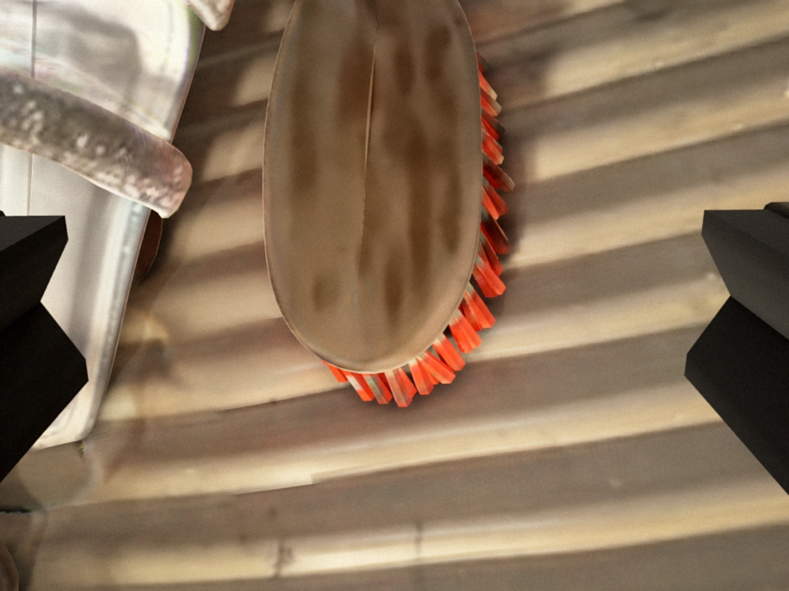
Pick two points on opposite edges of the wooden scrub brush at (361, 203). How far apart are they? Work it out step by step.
Actual size ≈ 7.2 cm
Edge pixels: (262, 203), (504, 203)
Size in pixels = 504 - 262 = 242 px
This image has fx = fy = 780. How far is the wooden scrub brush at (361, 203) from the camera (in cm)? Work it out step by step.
Distance from the camera = focal length * actual size / size in pixels = 780 * 7.2 / 242 = 23.2 cm
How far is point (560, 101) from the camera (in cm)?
25.2
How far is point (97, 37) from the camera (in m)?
0.218
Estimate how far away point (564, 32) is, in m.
0.256
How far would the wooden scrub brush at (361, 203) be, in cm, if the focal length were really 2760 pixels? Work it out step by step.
Distance from the camera = focal length * actual size / size in pixels = 2760 * 7.2 / 242 = 82.1 cm
